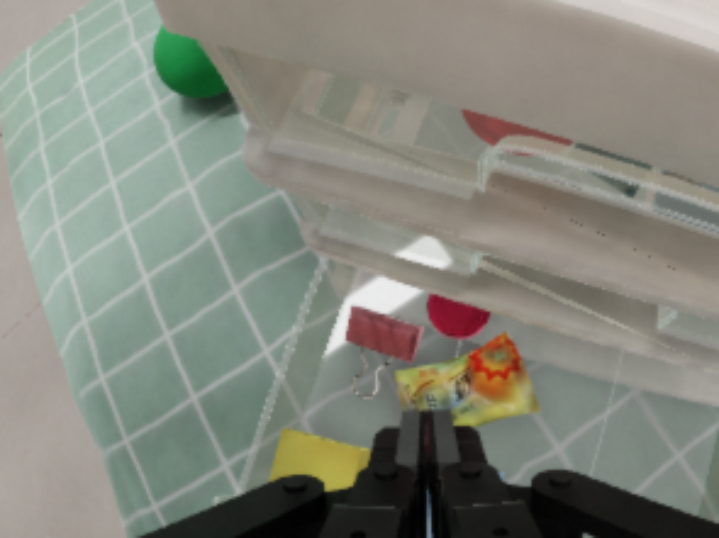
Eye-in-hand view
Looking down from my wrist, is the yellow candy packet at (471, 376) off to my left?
no

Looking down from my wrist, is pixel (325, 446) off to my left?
yes

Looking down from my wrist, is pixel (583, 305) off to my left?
no

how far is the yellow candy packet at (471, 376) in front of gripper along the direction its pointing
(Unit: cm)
around 9 centimetres

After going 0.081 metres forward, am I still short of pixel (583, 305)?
no

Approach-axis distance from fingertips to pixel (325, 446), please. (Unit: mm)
around 62 millimetres

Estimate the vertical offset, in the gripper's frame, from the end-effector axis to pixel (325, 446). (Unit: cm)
down by 3 centimetres

